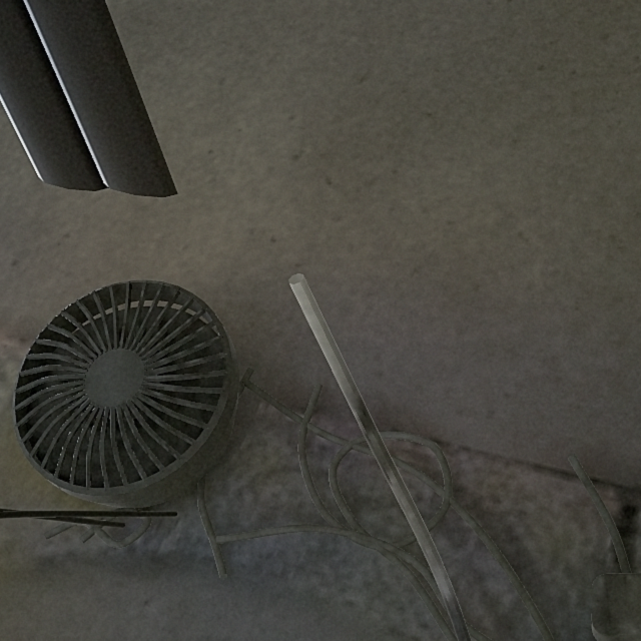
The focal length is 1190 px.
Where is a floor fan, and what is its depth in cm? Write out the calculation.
Pixel: (94, 406)
Opposite edges: (102, 504), (152, 280)
Span in the image = √((152 - 102)² + (504 - 280)²) = 230 px
Real span ≈ 21.2 cm
Distance = focal length · real span / span in the image = 1190 · 21.2 / 230 = 109.7 cm
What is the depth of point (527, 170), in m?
1.183
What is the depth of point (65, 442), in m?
1.020
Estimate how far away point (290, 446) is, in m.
1.060
